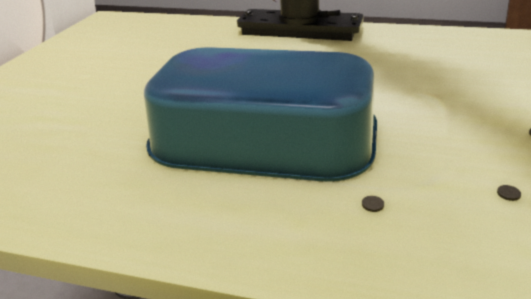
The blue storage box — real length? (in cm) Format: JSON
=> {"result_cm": 21.9}
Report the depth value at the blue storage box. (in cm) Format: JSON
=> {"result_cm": 48.4}
